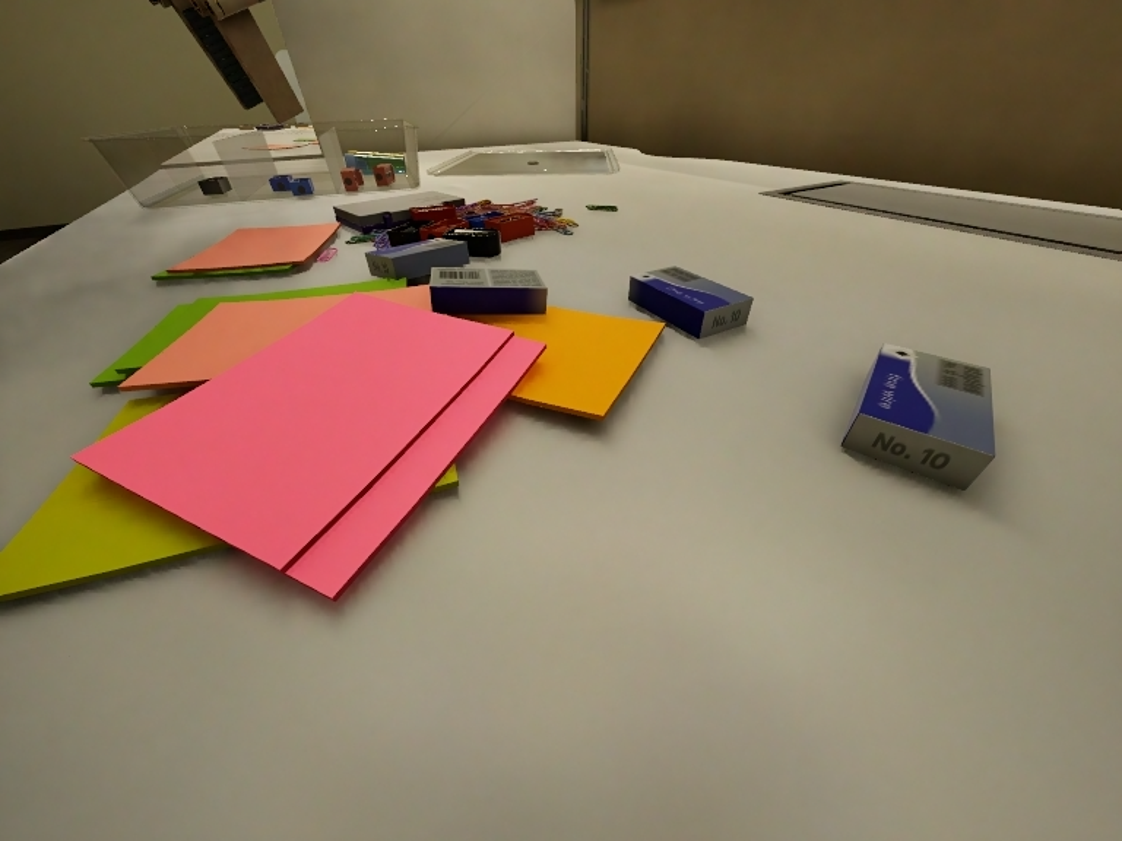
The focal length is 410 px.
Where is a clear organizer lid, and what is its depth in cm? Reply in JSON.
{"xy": [586, 156], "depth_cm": 68.7}
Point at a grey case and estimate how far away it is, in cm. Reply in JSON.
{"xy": [355, 219], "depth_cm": 32.2}
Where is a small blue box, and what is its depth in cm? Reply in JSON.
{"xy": [902, 425], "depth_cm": 10.8}
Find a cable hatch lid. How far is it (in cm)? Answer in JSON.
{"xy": [1059, 232], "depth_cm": 28.8}
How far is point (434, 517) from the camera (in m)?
0.10
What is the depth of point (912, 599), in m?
0.08
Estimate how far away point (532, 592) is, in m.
0.09
